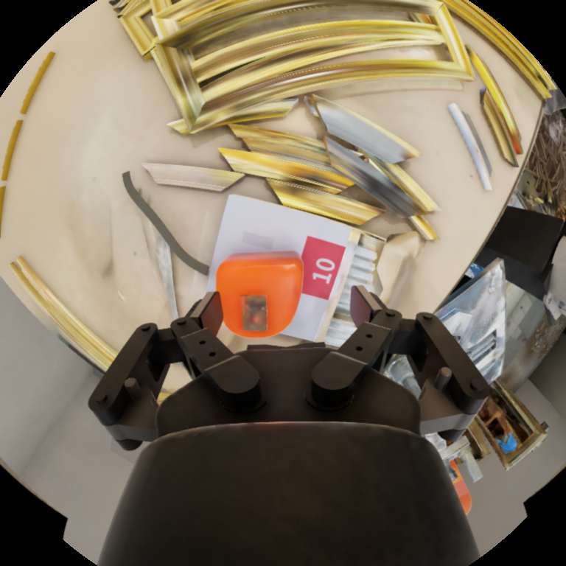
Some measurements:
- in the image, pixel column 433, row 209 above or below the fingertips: above
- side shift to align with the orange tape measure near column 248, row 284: left: 3 cm
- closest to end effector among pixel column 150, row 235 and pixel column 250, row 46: pixel column 150, row 235
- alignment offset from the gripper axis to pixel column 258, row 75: left: 3 cm, up: 19 cm
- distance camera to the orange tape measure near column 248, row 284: 18 cm
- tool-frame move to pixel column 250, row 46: left: 3 cm, up: 22 cm, forward: 7 cm
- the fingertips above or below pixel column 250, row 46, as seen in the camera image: below
